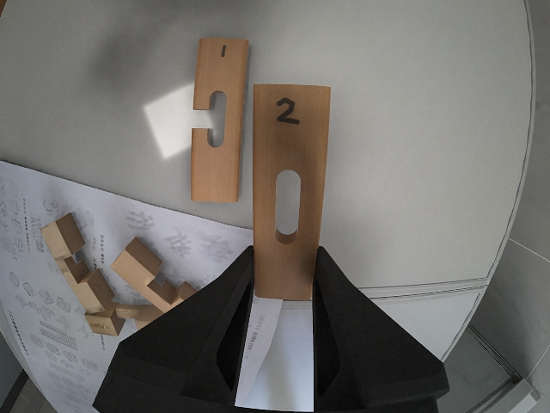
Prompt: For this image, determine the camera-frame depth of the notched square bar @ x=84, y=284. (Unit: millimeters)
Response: Around 129 millimeters.

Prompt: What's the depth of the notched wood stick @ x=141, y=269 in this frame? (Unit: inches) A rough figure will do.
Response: Depth: 5 inches.

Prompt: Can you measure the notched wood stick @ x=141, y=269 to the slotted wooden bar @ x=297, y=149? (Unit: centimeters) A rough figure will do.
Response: approx 11 centimeters

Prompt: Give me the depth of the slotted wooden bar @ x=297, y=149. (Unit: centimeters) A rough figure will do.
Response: Roughly 9 centimeters from the viewpoint.

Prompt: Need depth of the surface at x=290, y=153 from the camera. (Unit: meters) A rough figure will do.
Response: Around 0.09 meters.

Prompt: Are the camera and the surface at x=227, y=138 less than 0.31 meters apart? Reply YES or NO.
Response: YES.

